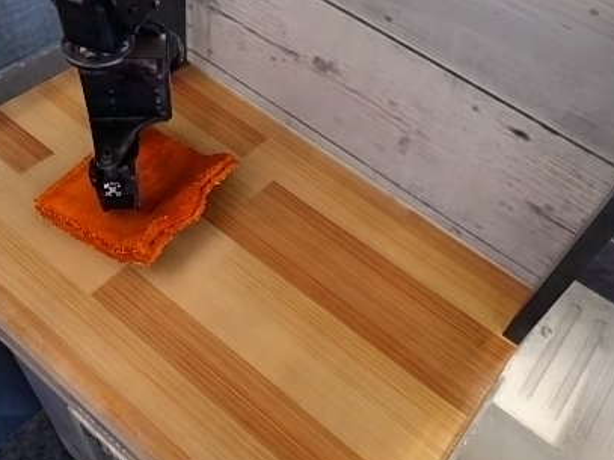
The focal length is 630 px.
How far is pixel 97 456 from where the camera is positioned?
0.540 meters

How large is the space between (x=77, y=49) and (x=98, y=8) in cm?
3.6

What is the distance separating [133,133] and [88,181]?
7.5cm

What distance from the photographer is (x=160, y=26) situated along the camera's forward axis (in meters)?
0.344

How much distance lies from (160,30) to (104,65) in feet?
0.128

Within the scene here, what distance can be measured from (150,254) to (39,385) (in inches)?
11.39

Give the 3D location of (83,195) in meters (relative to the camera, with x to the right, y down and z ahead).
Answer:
(-0.147, -0.023, 0.410)

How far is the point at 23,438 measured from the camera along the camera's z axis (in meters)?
0.831

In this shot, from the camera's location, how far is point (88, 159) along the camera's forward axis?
0.430 metres

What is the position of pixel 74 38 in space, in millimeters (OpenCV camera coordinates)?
(-122, -101, 326)

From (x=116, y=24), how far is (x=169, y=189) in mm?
128

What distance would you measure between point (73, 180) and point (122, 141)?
82 mm

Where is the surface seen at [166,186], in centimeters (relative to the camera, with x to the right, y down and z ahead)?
(-9.5, -3.0, 42.3)

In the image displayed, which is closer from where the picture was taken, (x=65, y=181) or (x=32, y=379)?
(x=65, y=181)

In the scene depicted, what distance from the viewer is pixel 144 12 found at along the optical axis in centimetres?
33.2

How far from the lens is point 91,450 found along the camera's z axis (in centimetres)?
52.3

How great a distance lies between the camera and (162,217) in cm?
38.5

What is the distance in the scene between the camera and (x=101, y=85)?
344 millimetres

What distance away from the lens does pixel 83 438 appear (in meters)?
0.504

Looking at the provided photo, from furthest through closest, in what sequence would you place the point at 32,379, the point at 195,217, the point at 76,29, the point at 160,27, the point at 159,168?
1. the point at 32,379
2. the point at 159,168
3. the point at 195,217
4. the point at 160,27
5. the point at 76,29

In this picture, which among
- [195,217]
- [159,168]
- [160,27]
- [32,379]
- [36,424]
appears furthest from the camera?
[36,424]

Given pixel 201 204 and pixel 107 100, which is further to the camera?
pixel 201 204
